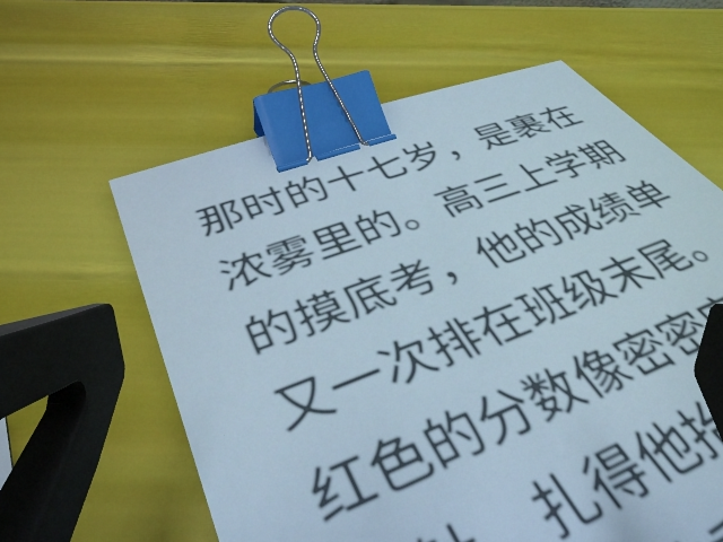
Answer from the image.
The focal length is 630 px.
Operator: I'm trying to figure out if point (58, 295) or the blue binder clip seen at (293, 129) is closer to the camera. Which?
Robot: That's point (58, 295).
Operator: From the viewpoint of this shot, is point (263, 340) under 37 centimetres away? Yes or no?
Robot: Yes.
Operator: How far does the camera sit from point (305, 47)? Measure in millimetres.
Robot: Roughly 305 millimetres.
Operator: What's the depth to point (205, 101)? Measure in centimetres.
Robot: It's about 27.4 centimetres away.
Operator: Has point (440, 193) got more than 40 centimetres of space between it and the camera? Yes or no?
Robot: No.
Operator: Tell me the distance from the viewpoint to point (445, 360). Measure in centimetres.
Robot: The depth is 18.3 centimetres.
